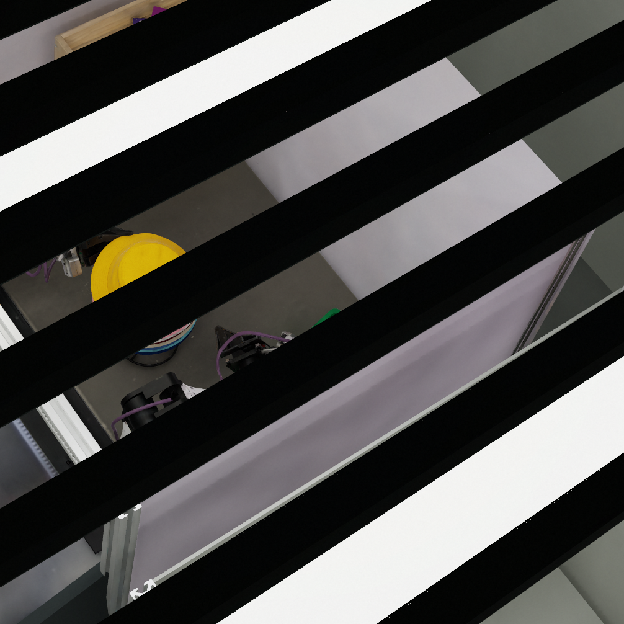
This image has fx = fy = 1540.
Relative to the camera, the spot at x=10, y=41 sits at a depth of 3.5 meters.
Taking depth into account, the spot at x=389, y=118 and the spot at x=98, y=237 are 0.7 meters apart.
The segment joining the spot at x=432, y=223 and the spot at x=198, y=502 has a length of 1.0 meters.
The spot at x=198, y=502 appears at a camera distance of 2.7 meters.
